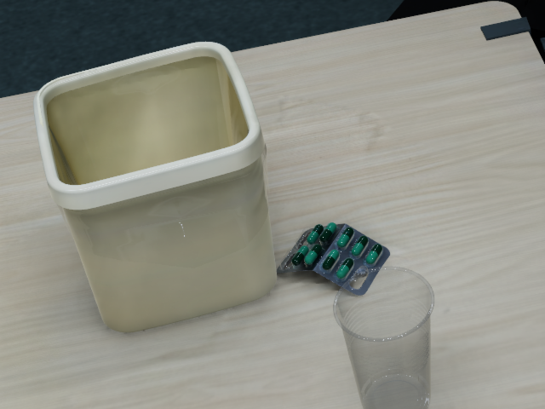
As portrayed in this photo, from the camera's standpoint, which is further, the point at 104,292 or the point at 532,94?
the point at 532,94

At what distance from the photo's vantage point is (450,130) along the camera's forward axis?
4.266ft

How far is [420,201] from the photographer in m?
1.236

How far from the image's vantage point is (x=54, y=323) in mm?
1188

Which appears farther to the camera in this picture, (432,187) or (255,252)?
(432,187)

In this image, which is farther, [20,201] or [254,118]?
[20,201]

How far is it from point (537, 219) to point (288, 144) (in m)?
0.238

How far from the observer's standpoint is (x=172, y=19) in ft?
8.633

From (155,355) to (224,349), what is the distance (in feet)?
0.174

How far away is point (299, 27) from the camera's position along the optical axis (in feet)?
8.387

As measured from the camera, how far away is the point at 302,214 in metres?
1.245

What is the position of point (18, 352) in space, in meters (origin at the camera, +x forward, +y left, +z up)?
(1.169, 0.196, -0.114)

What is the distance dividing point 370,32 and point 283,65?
0.091 m

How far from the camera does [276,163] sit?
130.0 cm

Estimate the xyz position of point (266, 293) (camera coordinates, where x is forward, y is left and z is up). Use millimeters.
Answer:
(1177, 5, -69)

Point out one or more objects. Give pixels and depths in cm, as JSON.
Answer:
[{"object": "cream square bin", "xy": [140, 282], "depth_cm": 113.4}, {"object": "clear plastic cup", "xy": [385, 366], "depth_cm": 101.4}]

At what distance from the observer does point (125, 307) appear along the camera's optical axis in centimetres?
114.7

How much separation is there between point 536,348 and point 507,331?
2.7 cm
